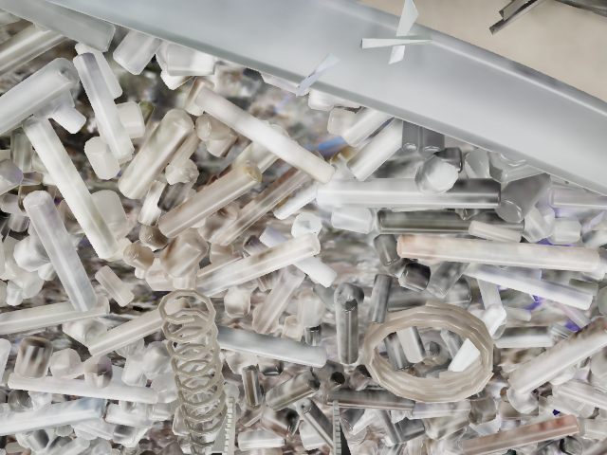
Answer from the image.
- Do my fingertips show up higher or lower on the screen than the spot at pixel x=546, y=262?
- lower
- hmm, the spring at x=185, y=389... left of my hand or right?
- left
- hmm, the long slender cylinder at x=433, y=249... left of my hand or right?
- right
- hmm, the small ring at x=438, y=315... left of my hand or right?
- right
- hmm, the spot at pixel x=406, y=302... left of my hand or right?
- right
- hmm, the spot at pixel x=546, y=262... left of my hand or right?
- right
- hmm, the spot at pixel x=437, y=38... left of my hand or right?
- right
